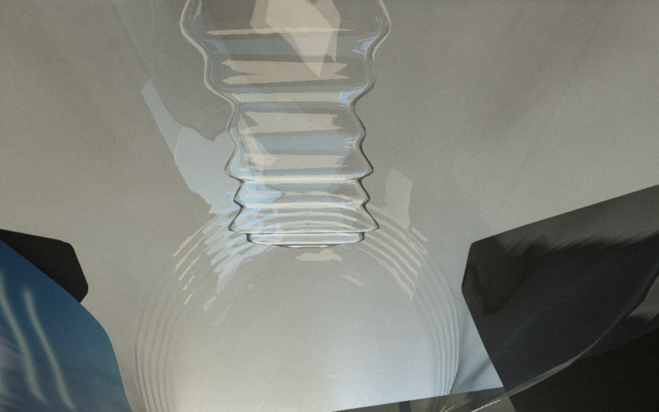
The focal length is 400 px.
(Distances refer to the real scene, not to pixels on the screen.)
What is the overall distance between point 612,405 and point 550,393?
0.011 m

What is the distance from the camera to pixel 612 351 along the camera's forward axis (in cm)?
3.8

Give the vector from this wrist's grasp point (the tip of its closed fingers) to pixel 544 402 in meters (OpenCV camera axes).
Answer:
(0.037, 0.013, -0.026)

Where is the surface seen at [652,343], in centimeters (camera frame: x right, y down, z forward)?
(2.7, 1.2, 3.4)

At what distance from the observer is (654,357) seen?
0.034 meters

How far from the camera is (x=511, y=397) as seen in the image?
5.8cm

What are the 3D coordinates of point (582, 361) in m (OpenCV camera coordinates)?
(0.027, 0.017, 0.043)

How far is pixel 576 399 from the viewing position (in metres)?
0.044

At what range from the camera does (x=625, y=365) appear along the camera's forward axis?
0.037 meters

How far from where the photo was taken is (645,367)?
3.5cm

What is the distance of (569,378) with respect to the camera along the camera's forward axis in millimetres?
45

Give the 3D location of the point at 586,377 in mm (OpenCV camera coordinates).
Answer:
(27, 18, 42)

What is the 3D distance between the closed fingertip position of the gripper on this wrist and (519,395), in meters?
0.045

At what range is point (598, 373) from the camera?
0.133 feet

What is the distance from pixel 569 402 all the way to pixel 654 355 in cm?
1.5

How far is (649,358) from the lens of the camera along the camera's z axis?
3.4cm
